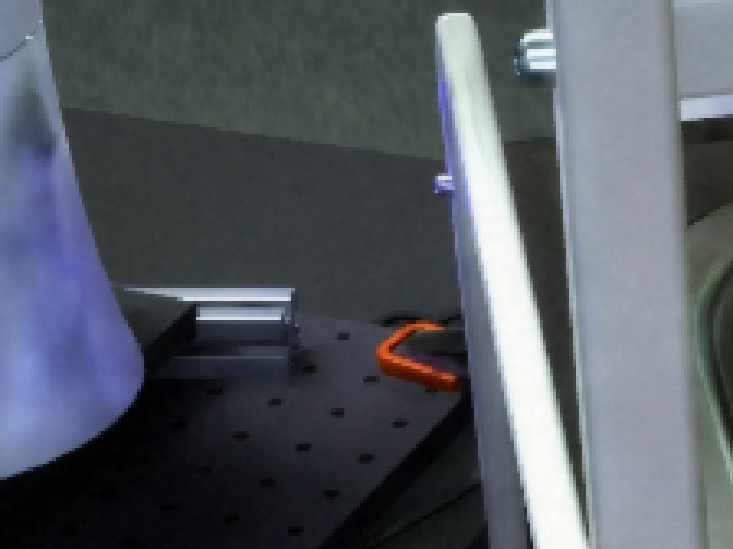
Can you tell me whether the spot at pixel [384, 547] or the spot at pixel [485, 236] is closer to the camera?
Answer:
The spot at pixel [485, 236]
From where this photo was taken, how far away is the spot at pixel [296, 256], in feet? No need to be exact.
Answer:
Around 6 feet
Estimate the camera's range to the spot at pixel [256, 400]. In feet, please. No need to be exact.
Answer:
Around 5 feet
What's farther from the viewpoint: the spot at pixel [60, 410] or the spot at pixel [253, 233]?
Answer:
The spot at pixel [253, 233]
